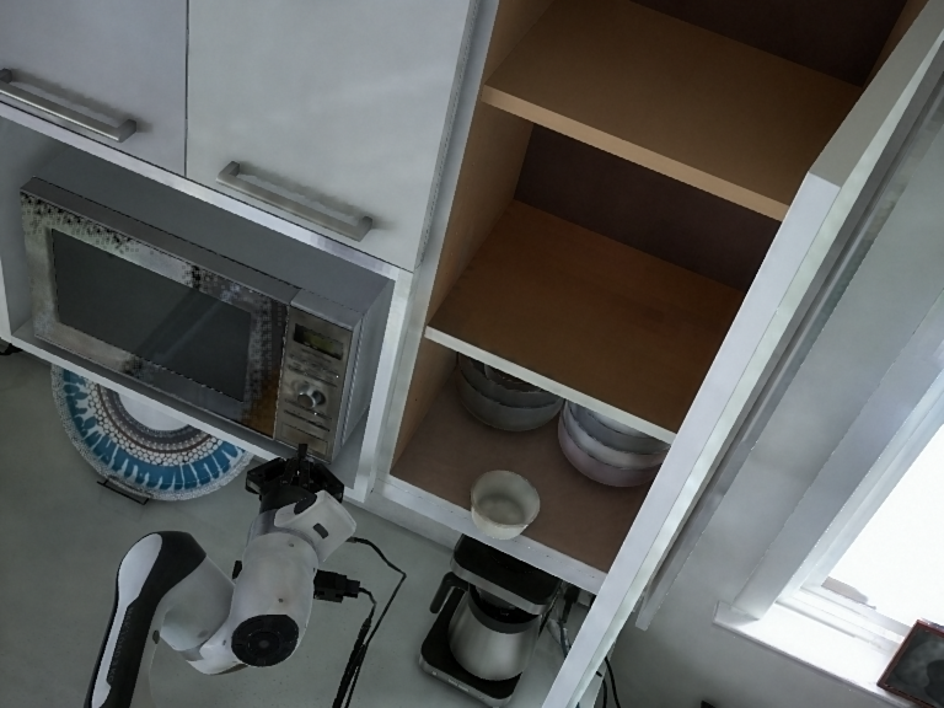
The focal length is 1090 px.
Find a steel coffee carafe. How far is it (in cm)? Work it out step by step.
Location: (494, 642)
Edges: (429, 607), (533, 657)
Span in the image = √((533 − 429)² + (657 − 607)²) = 115 px
Real span ≈ 19.5 cm
Depth = focal length × real span / span in the image = 1090 × 19.5 / 115 = 184.8 cm
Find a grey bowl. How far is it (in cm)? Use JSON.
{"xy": [493, 409], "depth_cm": 152.2}
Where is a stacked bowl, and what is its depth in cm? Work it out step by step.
Location: (602, 432)
Edges: (575, 417), (655, 452)
Span in the image = √((655 − 575)² + (452 − 417)²) = 87 px
Real span ≈ 11.8 cm
Depth = focal length × real span / span in the image = 1090 × 11.8 / 87 = 147.8 cm
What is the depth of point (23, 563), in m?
1.878
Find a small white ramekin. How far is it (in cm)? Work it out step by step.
Location: (505, 516)
Edges: (471, 505), (539, 505)
Span in the image = 539 − 471 = 68 px
Real span ≈ 9.3 cm
Depth = focal length × real span / span in the image = 1090 × 9.3 / 68 = 149.1 cm
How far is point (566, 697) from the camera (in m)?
0.928
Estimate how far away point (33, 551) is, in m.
1.898
